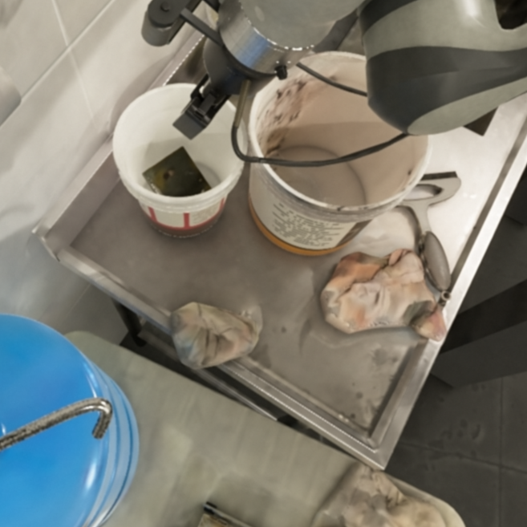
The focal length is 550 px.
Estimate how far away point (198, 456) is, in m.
0.873
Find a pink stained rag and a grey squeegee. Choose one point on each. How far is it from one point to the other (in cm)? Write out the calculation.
Pink stained rag: at (370, 284), depth: about 81.5 cm
Grey squeegee: at (428, 243), depth: about 86.8 cm
Difference across the image: about 12.3 cm
Depth difference = 86.8 - 81.5 = 5.3 cm
Total distance = sqrt(difference across the image^2 + depth difference^2) = sqrt(12.3^2 + 5.3^2) = 13.4 cm
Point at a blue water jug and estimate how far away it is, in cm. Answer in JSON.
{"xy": [2, 484], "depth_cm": 51.4}
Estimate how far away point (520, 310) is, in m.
1.155
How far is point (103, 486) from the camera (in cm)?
55.4
